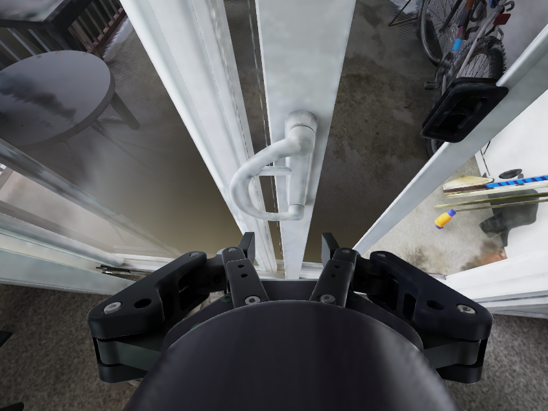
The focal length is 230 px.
Judge whether pixel <459, 373> lies more than 4cm away from the camera.
Options: Yes | No
Yes

How far back from the lens is pixel <454, 380>?
Options: 3.8cm | 7.7cm | 0.9cm | 1.9cm
7.7cm

From this vantage point, how far off is pixel <522, 329>?
Options: 99.3cm | 65.9cm
99.3cm

Farther one, pixel <213, 281> or pixel <472, 112>?
Options: pixel <213, 281> | pixel <472, 112>
pixel <472, 112>

Pixel <515, 403>: less than 67cm from camera?
Options: Yes | No
No

